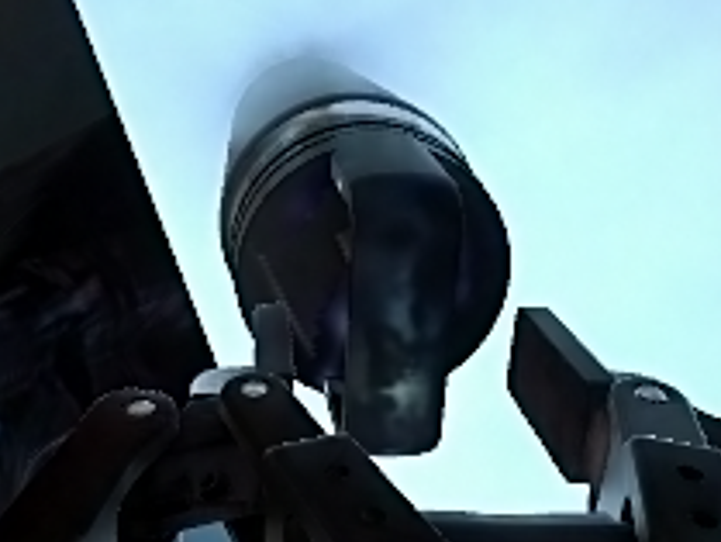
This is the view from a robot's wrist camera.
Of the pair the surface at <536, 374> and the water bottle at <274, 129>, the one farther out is the water bottle at <274, 129>.
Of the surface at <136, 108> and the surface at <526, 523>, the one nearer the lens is the surface at <526, 523>.
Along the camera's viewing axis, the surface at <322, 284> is 7 in out.
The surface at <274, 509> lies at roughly 4 in from the camera.
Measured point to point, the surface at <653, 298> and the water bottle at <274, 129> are 14 in apart.
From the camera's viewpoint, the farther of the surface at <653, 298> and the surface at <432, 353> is the surface at <653, 298>.
